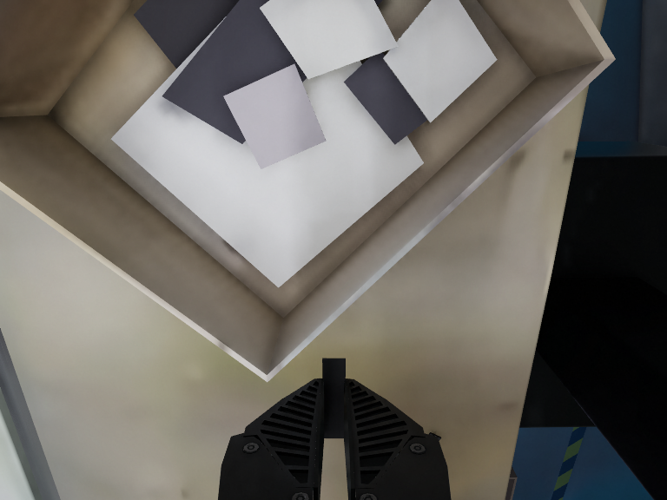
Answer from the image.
sideways move to the pale grey square card at 263,121:
3.5cm to the left.
fingers to the pale grey square card at 263,121 forward along the gripper's axis:
4.5cm.
